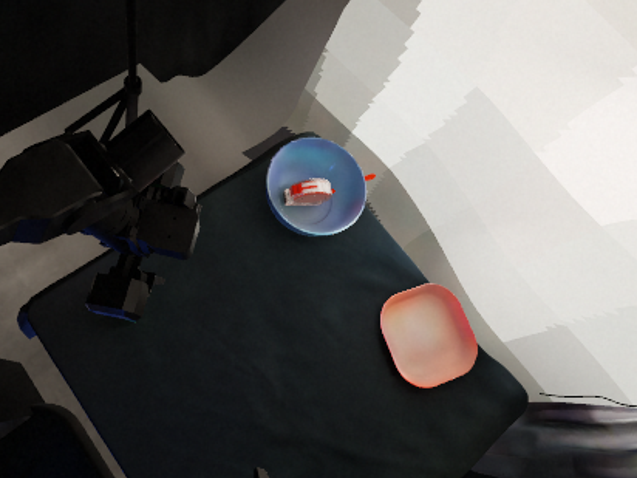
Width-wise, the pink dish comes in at 12.5 cm.
